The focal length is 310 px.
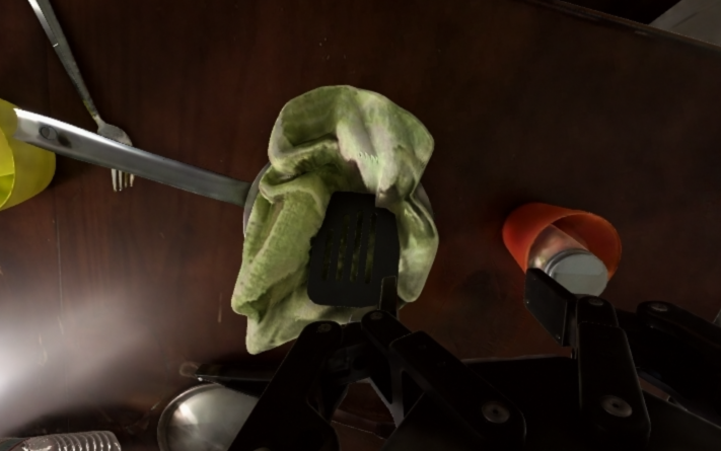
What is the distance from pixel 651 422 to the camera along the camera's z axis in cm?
5.9

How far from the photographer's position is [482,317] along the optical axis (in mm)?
342

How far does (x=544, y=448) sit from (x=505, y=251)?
0.952 feet

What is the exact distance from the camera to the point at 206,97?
0.319 metres

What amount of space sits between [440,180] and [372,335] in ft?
0.773

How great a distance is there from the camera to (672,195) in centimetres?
28.0

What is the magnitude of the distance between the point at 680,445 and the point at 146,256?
0.434 meters

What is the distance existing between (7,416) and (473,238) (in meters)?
0.636

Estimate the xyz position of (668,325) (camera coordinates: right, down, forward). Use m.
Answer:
(0.101, 0.033, 0.087)

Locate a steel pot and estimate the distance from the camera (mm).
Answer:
(205, 184), 262 mm

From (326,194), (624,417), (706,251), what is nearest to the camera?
(624,417)

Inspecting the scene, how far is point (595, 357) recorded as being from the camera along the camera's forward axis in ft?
0.234

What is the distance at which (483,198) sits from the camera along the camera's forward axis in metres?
0.307

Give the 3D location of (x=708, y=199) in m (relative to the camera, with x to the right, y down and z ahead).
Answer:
(0.368, -0.027, 0.276)

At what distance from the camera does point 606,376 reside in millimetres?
65

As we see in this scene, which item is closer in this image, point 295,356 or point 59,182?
point 295,356

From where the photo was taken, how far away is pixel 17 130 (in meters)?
0.242

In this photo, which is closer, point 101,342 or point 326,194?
point 326,194
